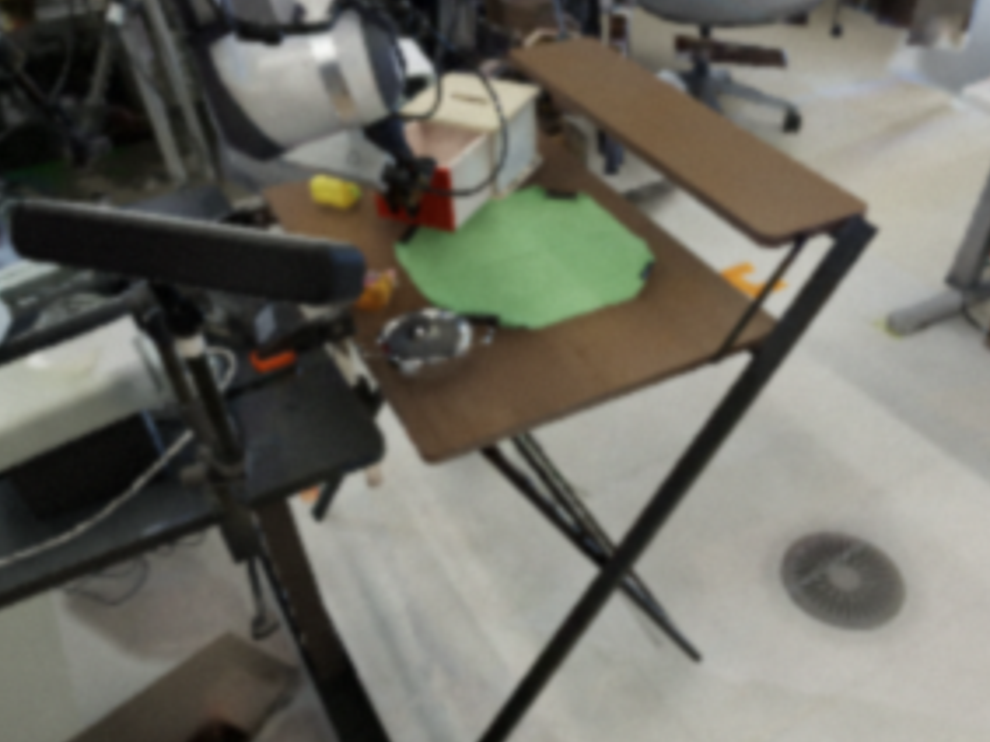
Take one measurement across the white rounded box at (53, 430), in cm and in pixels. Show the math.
Real size: about 14.9 cm
Edges: (18, 336), (83, 507)
Size in the image = sqrt((83 - 18)^2 + (507 - 336)^2) = 183 px
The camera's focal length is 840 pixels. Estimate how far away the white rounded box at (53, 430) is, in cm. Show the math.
Distance from the camera = focal length * real size / size in the image = 840 * 14.9 / 183 = 68.4 cm
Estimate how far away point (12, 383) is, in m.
0.65
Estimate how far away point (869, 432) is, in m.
1.88
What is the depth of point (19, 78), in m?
1.08
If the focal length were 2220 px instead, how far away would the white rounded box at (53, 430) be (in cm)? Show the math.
Distance from the camera = focal length * real size / size in the image = 2220 * 14.9 / 183 = 180.8 cm
